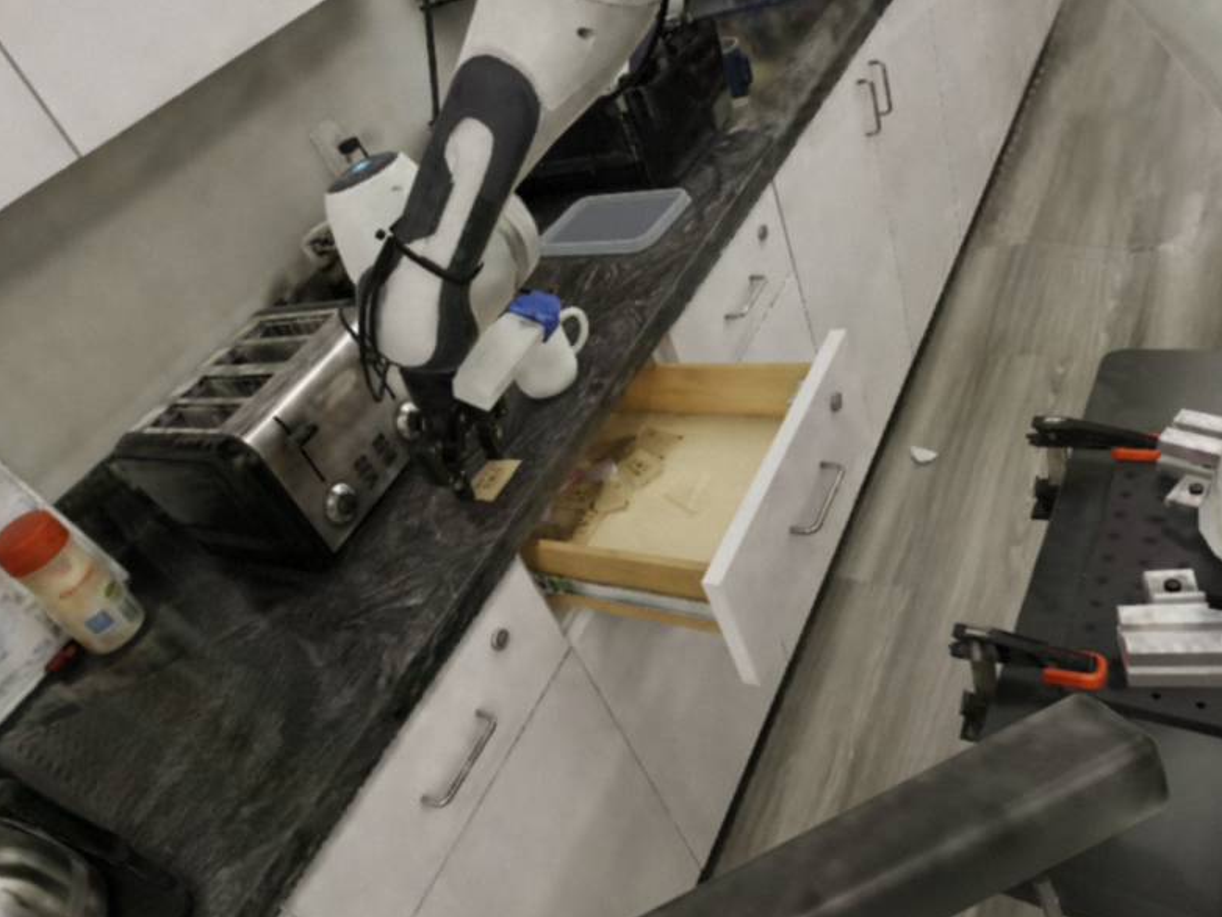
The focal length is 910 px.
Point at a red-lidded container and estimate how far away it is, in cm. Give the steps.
Pixel: (86, 609)
Opposite edges: (9, 522), (128, 641)
Size in the image = sqrt((128 - 9)^2 + (641 - 522)^2) = 168 px
Actual size: about 18.4 cm
Depth = focal length * actual size / size in the image = 910 * 18.4 / 168 = 99.7 cm
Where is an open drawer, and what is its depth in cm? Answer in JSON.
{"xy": [761, 499], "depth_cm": 90.0}
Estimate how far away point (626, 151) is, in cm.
142.3
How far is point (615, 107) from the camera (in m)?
1.377
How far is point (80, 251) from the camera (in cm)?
119.0
